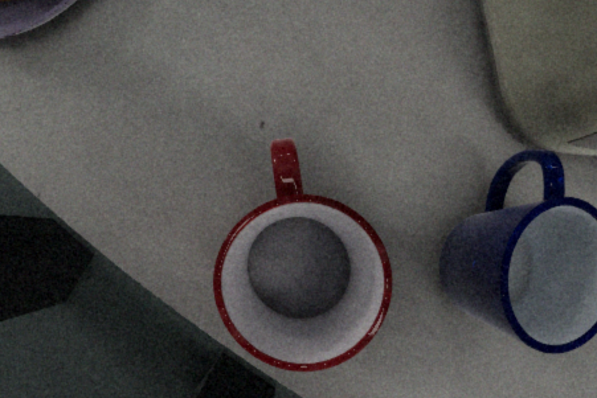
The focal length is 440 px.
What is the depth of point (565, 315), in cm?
20.5
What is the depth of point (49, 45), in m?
0.278
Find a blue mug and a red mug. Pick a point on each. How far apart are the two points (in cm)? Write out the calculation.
Blue mug: at (502, 261), depth ≈ 17.9 cm
Red mug: at (291, 278), depth ≈ 26.3 cm
Offset in the image plane ≈ 9.5 cm
Depth offset = 26.3 − 17.9 = 8.4 cm
Straight-line distance = √(offset in the image plane² + depth offset²) = √(9.5² + 8.4²) = 12.7 cm
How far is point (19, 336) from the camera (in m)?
0.905
